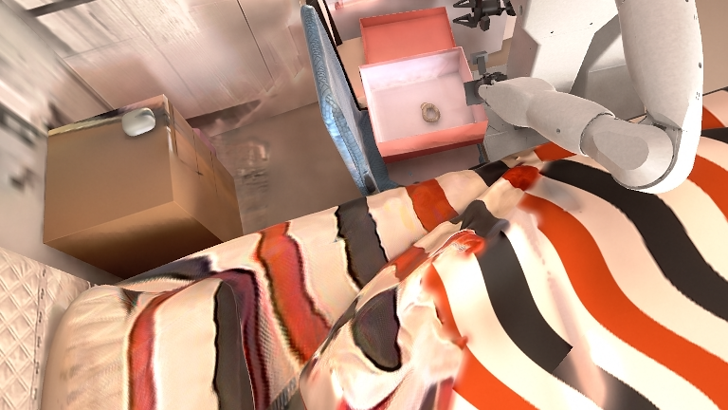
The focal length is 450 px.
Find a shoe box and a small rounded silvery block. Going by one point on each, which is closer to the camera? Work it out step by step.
Shoe box: pixel (391, 115), depth: about 146.7 cm
Small rounded silvery block: pixel (146, 121), depth: about 132.2 cm
Compare the depths: 132.2 < 146.7
Answer: small rounded silvery block
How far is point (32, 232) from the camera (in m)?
1.225
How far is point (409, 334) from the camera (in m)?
0.979
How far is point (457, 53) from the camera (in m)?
1.420
